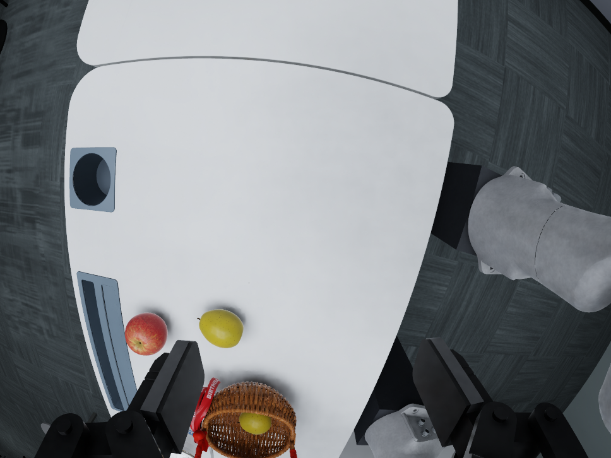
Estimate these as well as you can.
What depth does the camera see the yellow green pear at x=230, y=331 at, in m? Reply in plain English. From where the picture was taken, the yellow green pear at x=230, y=331 is about 0.395 m away.
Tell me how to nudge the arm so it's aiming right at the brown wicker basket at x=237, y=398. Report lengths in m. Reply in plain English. In the wrist camera view, aligning the jaws with the brown wicker basket at x=237, y=398 takes a move of 0.095 m to the left and 0.279 m down.
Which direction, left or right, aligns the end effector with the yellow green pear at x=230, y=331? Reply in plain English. With the gripper as reference, the yellow green pear at x=230, y=331 sits to the left.
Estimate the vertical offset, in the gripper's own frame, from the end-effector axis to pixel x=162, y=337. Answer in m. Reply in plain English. The up/down move of the end effector in its own frame that lines it up with pixel x=162, y=337 is 0.187 m down.
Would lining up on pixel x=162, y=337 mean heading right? no
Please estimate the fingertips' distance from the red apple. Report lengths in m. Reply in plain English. Distance from the fingertips to the red apple: 0.368 m.
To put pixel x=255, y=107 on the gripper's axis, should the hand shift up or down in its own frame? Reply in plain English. In the gripper's frame, pointing straight at pixel x=255, y=107 requires the gripper to move up.
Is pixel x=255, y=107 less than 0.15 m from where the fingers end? no
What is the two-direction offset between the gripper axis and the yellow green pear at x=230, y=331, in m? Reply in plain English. In the gripper frame, pointing the fingers straight at the yellow green pear at x=230, y=331 calls for a shift of 0.097 m to the left and 0.164 m down.
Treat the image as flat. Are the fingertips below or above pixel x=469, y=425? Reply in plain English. In the image, the fingertips are above pixel x=469, y=425.
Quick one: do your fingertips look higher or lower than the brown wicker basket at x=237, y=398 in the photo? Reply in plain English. In the photo, the fingertips appear higher than the brown wicker basket at x=237, y=398.
